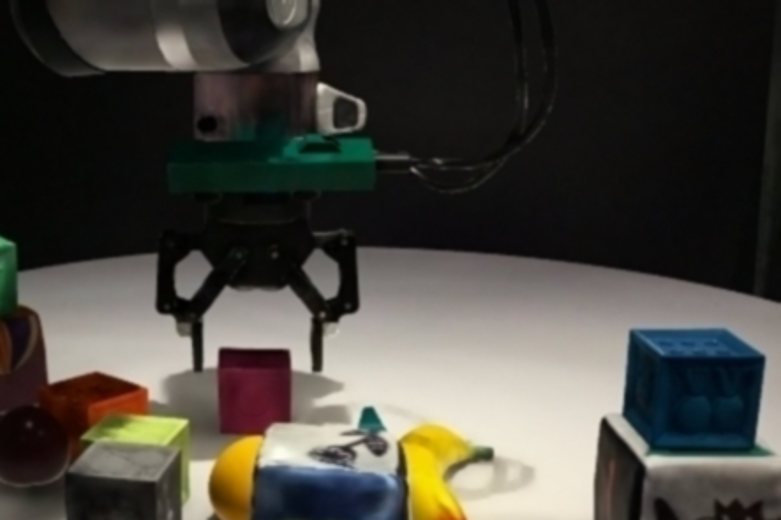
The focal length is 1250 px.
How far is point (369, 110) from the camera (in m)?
1.717
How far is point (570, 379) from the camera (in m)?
1.055
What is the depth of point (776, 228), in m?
1.627
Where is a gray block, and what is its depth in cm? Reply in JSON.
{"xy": [124, 490], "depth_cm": 69.5}
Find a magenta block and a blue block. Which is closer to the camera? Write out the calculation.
Magenta block: at (267, 385), depth ≈ 90.7 cm
Blue block: at (686, 371), depth ≈ 65.7 cm
Depths: 65.7 < 90.7
Answer: blue block
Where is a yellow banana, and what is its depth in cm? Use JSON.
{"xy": [422, 450], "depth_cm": 78.9}
